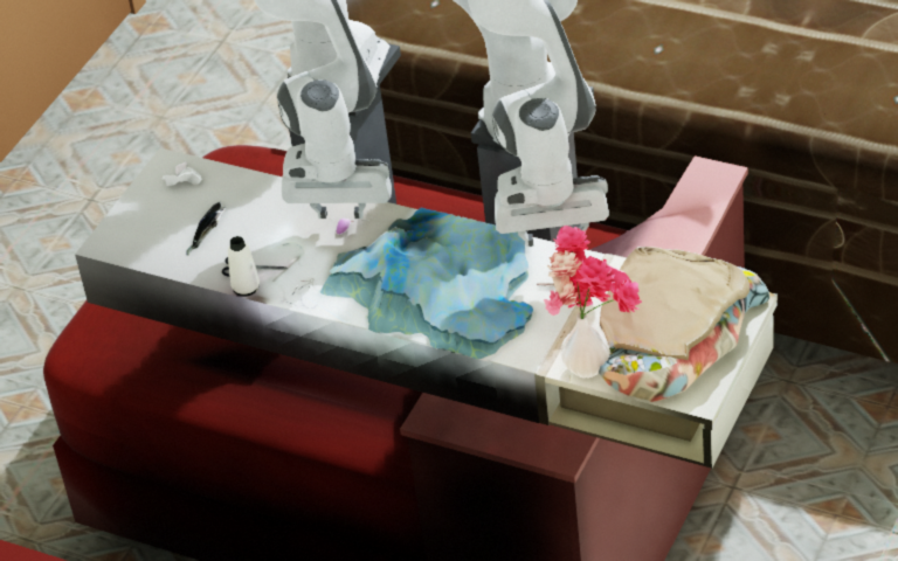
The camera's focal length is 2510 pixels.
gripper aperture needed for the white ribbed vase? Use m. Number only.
0.08

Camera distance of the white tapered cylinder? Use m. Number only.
4.54

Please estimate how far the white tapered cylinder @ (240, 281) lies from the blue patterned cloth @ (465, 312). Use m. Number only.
0.42

